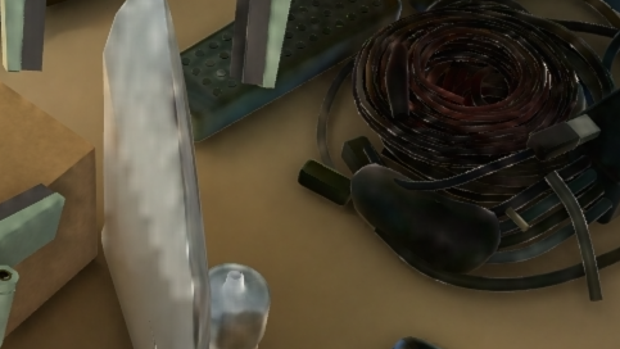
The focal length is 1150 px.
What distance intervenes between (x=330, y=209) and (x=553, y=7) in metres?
0.216

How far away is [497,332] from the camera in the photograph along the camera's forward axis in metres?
0.541

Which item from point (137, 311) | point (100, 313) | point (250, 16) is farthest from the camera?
point (100, 313)

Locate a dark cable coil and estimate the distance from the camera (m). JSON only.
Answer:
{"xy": [407, 123], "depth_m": 0.562}

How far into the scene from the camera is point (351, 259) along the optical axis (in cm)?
55.7

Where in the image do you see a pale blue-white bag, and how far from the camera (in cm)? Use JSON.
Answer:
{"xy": [157, 209], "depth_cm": 38.8}

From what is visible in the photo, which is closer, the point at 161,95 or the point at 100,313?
the point at 161,95

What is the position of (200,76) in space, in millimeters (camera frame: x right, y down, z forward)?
(-56, -51, 592)

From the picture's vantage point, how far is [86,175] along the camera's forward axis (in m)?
0.482

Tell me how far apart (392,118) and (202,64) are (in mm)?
106

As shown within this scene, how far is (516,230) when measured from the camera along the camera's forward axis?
582mm

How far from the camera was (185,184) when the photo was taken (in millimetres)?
373

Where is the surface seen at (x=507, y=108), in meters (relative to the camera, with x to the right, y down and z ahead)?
(0.097, -0.033, 0.574)

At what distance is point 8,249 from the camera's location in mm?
431

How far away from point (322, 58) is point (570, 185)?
5.81 inches

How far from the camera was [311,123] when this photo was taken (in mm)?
610

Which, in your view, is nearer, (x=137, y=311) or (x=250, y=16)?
(x=250, y=16)

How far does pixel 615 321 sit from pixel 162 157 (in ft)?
0.886

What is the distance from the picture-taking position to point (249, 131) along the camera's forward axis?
1.972 ft
